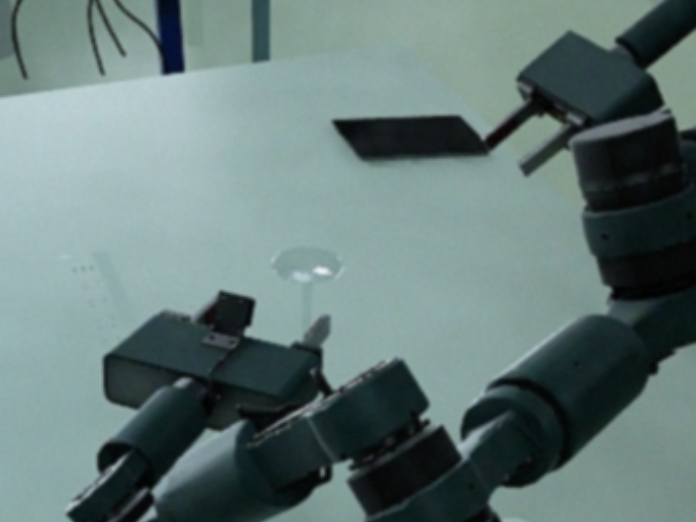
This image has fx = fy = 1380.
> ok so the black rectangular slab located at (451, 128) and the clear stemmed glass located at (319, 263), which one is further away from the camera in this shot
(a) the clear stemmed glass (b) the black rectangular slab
(b)
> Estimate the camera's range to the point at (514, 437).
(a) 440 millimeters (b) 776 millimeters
(b)
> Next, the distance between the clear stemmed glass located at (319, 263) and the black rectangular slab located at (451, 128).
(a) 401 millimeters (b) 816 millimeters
(b)
